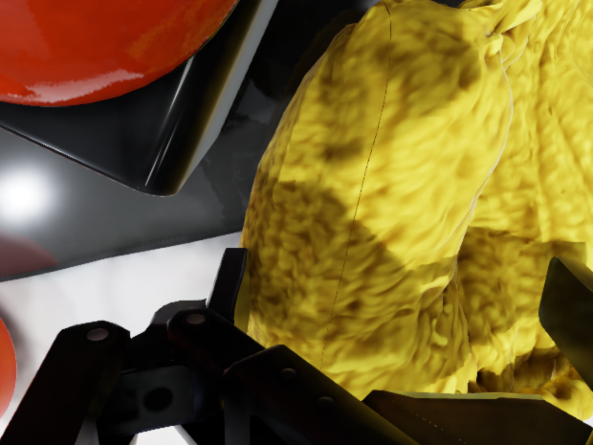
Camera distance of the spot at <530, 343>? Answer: Depth: 176 millimetres.
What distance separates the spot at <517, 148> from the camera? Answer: The depth is 160 millimetres.
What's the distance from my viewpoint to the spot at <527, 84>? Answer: Maybe 158 millimetres.
